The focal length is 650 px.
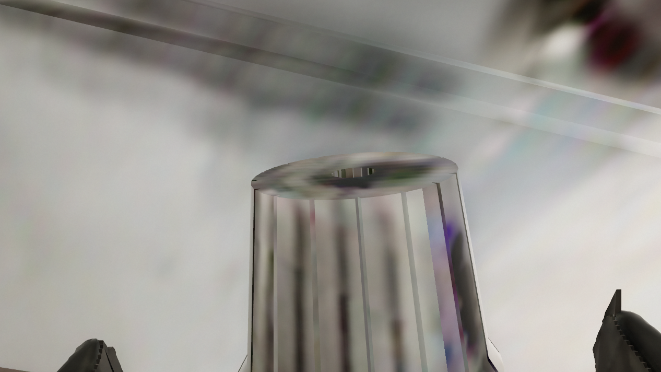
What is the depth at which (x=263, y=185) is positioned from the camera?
0.370 feet

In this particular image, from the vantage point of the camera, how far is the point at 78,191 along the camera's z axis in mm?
142

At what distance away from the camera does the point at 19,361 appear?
0.523ft

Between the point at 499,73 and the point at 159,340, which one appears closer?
the point at 499,73

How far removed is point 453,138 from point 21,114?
0.090m

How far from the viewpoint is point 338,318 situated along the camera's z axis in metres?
0.102

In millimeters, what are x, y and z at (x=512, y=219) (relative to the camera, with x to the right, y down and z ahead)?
(40, 7, 143)

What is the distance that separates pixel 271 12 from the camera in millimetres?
127

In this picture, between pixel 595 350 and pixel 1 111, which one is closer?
pixel 595 350

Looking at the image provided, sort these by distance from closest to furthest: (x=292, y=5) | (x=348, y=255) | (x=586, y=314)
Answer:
(x=348, y=255), (x=292, y=5), (x=586, y=314)

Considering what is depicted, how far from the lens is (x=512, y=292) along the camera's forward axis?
0.494 feet

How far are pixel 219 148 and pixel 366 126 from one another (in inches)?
1.24

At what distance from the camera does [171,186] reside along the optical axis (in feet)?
0.464

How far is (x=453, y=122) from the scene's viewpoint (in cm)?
13.5

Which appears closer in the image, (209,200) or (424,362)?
(424,362)

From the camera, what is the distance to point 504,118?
13.6cm

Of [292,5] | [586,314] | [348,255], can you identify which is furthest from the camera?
[586,314]

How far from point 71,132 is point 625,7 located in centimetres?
11.4

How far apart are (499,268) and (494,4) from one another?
0.059m

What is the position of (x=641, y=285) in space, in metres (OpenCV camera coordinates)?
(0.071, 0.023, 0.149)

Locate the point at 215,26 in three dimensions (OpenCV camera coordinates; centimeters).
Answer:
(-2.4, -3.2, 13.3)

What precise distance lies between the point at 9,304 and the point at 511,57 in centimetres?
12.6
